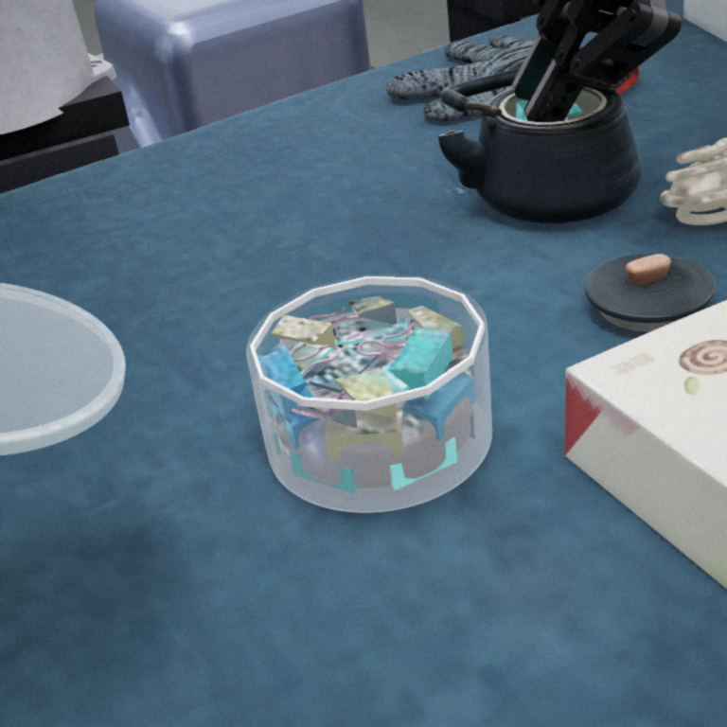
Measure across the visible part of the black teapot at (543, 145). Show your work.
True size ≈ 9.9 cm
Endpoints: (455, 168), (631, 124)
Apparent size = √((631 - 455)² + (168 - 124)²) = 181 px
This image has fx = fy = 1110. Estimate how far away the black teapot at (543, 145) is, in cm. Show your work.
Depth = focal length × true size / apparent size = 1110 × 9.9 / 181 = 60.7 cm
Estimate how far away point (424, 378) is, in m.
0.427
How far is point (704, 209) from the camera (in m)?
0.601
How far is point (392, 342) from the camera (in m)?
0.489
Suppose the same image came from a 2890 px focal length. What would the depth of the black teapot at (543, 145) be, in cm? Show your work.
Depth = focal length × true size / apparent size = 2890 × 9.9 / 181 = 158.1 cm
